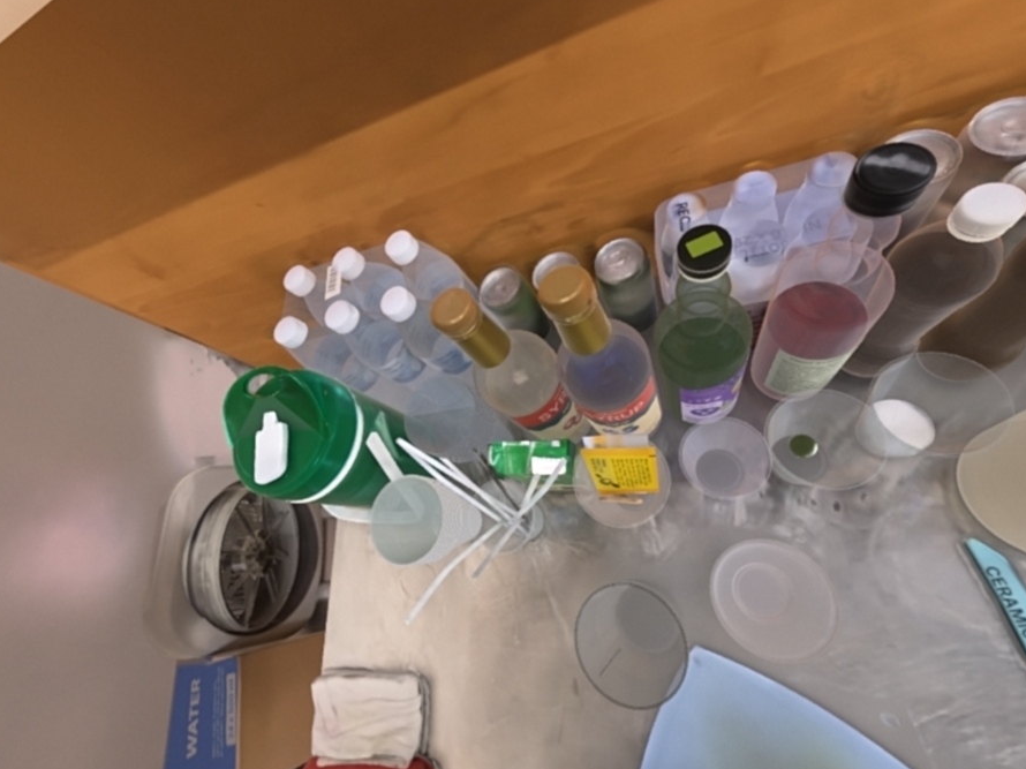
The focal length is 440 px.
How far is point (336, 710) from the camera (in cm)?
50.4
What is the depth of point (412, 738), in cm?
46.4
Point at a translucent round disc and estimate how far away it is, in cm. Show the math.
Position in the image: (769, 588)
Opposite edges: (743, 647), (805, 554)
Apparent size = √((805 - 743)² + (647 - 554)²) = 112 px
Physical size ≈ 9.0 cm
Distance from the camera = focal length · physical size / apparent size = 440 · 9.0 / 112 = 35.4 cm
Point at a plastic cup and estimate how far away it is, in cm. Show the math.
Position in the image: (942, 394)
Opposite edges: (939, 352), (941, 457)
Apparent size = √((941 - 939)² + (457 - 352)²) = 105 px
Physical size ≈ 8.1 cm
Distance from the camera = focal length · physical size / apparent size = 440 · 8.1 / 105 = 33.9 cm
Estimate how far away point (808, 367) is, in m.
0.356
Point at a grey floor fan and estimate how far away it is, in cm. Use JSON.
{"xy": [186, 610], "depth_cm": 104.9}
